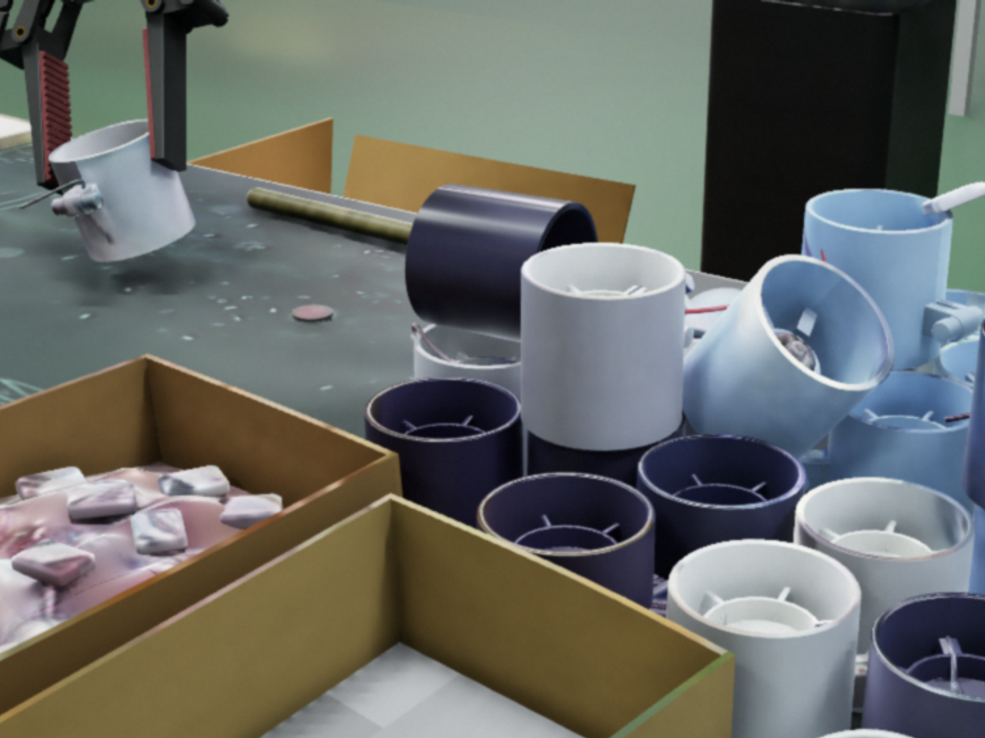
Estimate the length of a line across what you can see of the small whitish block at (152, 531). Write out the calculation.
Physical span ≈ 1.7 cm
Edges: (132, 534), (184, 527)
Apparent span = √((184 - 132)² + (534 - 527)²) = 52 px
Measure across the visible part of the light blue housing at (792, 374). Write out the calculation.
Physical span ≈ 5.5 cm
Edges: (726, 308), (840, 421)
Apparent span = √((840 - 726)² + (421 - 308)²) = 161 px
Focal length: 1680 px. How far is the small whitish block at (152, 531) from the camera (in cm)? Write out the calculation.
Distance from the camera = focal length × physical span / apparent span = 1680 × 1.7 / 52 = 54.9 cm
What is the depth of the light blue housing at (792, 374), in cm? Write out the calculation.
Distance from the camera = focal length × physical span / apparent span = 1680 × 5.5 / 161 = 57.4 cm
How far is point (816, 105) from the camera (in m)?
1.31
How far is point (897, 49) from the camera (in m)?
1.28
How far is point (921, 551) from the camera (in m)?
0.54
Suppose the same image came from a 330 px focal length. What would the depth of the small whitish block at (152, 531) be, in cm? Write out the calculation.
Distance from the camera = focal length × physical span / apparent span = 330 × 1.7 / 52 = 10.8 cm
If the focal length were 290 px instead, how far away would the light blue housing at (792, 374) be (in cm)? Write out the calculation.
Distance from the camera = focal length × physical span / apparent span = 290 × 5.5 / 161 = 9.9 cm
